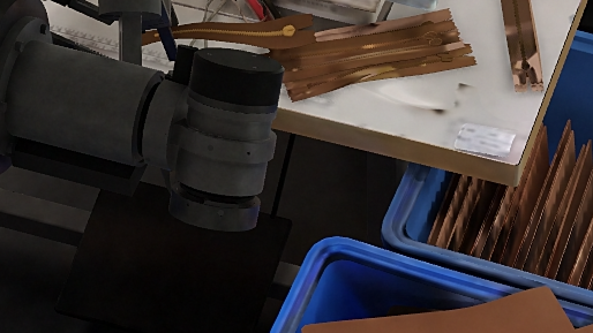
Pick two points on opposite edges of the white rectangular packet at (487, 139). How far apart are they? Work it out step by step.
Actual span ≈ 5.7 cm
Endpoints: (458, 134), (511, 144)
Apparent span = sqrt((511 - 458)^2 + (144 - 134)^2) = 54 px
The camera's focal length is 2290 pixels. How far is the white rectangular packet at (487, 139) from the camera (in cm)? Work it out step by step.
Distance from the camera = focal length * actual span / apparent span = 2290 * 5.7 / 54 = 241.7 cm
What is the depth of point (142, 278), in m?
3.184
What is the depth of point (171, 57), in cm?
243.5
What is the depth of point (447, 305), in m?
2.433
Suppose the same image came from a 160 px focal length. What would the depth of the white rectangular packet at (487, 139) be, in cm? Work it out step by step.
Distance from the camera = focal length * actual span / apparent span = 160 * 5.7 / 54 = 16.9 cm
